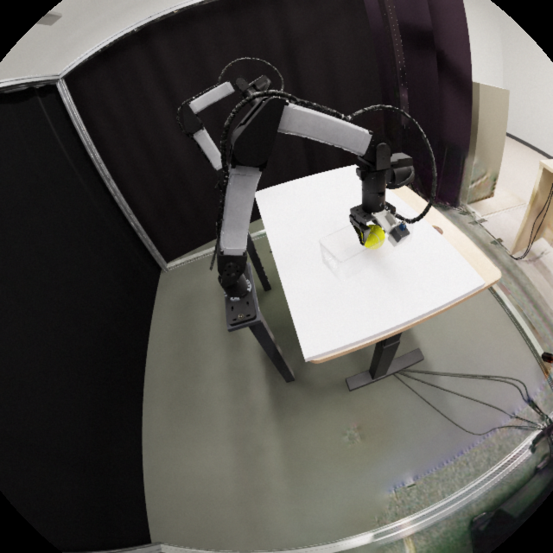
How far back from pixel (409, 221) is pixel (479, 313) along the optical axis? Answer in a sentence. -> From the viewpoint, pixel (479, 313) is farther than pixel (409, 221) by approximately 58 cm.
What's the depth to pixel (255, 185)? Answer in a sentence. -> Judging by eye, pixel (255, 185) is 41 cm from the camera.
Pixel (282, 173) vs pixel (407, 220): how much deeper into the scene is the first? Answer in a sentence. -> Pixel (282, 173) is more remote from the camera than pixel (407, 220) by 146 cm.
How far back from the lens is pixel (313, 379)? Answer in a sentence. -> Judging by eye, pixel (313, 379) is 107 cm from the camera.
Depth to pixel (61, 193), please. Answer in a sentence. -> Judging by eye, pixel (61, 193) is 92 cm from the camera.
